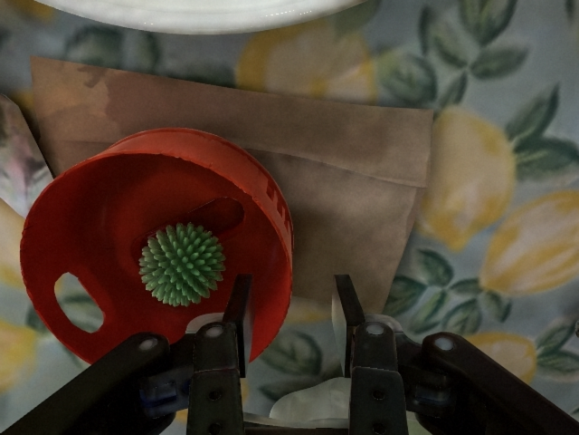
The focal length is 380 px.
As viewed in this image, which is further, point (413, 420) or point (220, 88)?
point (413, 420)

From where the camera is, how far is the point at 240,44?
203mm

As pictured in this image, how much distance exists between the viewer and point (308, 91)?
0.692 ft

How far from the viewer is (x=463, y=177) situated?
229mm

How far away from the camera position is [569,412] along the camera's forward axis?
29.0cm

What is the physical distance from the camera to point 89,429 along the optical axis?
0.286 ft

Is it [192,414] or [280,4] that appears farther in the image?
[280,4]

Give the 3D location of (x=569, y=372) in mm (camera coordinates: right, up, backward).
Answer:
(205, -113, -276)

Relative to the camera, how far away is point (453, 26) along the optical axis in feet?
0.664

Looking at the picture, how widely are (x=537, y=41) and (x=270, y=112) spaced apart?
0.492ft

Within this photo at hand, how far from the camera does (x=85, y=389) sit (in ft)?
0.299

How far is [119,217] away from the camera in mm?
213

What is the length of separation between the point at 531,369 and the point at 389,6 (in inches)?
10.41

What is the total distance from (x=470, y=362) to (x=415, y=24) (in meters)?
0.176

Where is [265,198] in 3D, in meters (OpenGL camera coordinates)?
(-0.011, 0.008, -0.168)

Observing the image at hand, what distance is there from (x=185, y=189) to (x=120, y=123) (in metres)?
0.051

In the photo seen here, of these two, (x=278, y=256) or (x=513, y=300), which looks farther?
(x=513, y=300)

